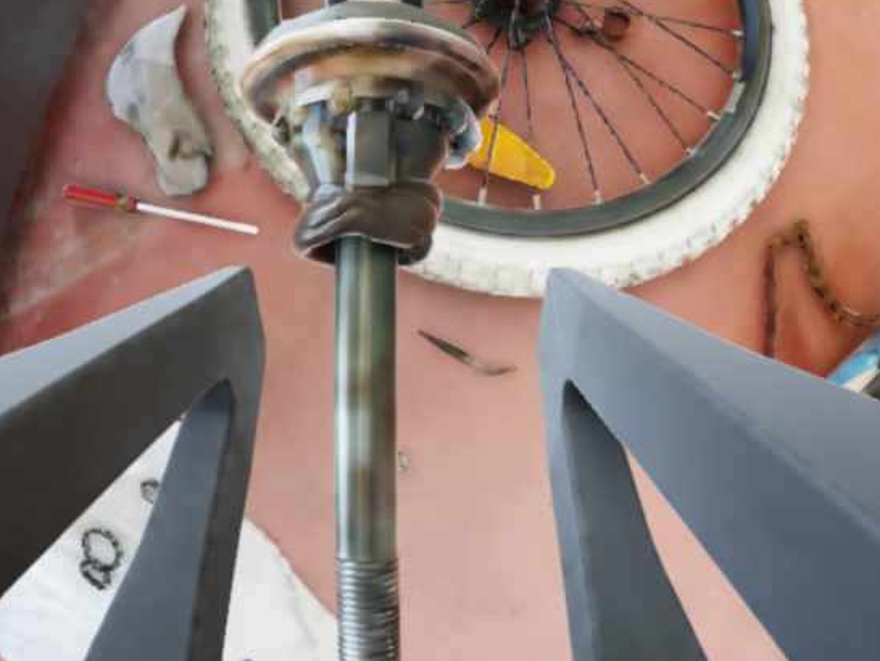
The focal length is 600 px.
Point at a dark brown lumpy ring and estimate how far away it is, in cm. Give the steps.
Position in the image: (411, 232)
Edges: (296, 224), (438, 221)
Size in the image = √((438 - 296)² + (224 - 221)²) = 142 px
True size ≈ 2.0 cm
Distance = focal length · true size / size in the image = 600 · 2.0 / 142 = 8.5 cm
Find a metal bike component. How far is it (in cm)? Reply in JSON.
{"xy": [353, 345], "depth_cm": 8.1}
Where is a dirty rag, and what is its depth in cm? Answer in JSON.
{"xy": [142, 84], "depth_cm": 32.1}
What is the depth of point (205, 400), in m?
0.064
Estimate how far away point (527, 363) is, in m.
0.337
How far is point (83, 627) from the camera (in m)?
0.321
